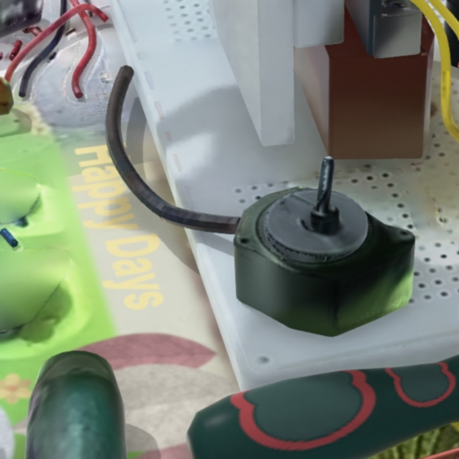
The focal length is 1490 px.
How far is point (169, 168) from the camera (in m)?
0.545
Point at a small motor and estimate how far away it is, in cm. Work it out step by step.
Location: (286, 276)
Edges: (256, 201), (380, 317)
Apparent size = sqrt((380 - 256)**2 + (317 - 201)**2) = 170 px
Real size ~ 5.5 cm
Depth = focal length * real size / apparent size = 1490 * 5.5 / 170 = 48.2 cm
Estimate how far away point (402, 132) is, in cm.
53.6
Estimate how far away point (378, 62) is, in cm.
51.6
